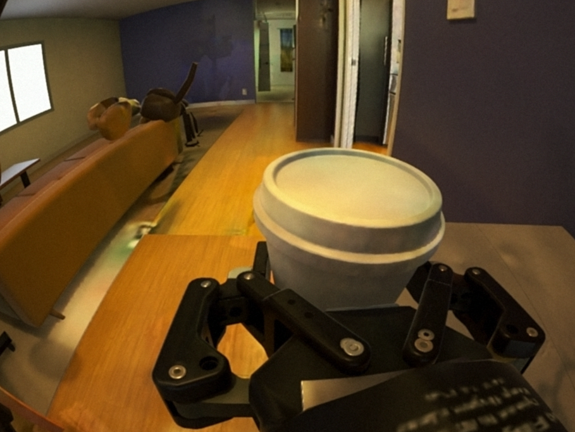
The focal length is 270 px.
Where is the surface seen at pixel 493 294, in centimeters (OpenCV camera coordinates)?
(9.1, 3.4, 9.2)

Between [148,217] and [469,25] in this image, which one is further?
[148,217]

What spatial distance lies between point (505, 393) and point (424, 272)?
100mm

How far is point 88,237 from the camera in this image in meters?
1.18

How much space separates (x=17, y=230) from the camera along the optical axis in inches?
27.45

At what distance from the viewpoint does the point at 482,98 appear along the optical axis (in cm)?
48.5

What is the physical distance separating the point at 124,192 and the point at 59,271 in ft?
2.42

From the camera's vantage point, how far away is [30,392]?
56.6 cm

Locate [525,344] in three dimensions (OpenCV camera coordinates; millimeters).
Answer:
(87, 45, 63)

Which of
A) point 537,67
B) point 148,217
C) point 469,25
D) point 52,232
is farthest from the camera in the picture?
point 148,217

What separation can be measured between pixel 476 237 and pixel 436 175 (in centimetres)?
55.4

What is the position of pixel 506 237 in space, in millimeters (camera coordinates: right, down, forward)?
(282, 25, 267)

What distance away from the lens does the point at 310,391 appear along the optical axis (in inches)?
2.37

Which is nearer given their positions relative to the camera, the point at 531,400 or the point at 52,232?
the point at 531,400

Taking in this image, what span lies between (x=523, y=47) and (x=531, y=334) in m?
0.58

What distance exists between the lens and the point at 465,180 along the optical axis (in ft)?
1.95

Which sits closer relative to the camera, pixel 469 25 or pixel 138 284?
pixel 469 25

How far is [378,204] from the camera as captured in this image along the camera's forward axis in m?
0.10

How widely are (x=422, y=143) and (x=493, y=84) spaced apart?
0.39 meters

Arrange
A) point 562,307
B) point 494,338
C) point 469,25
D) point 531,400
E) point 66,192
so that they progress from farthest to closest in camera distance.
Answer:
point 66,192, point 469,25, point 562,307, point 494,338, point 531,400

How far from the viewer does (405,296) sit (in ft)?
0.67

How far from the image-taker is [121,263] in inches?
50.17
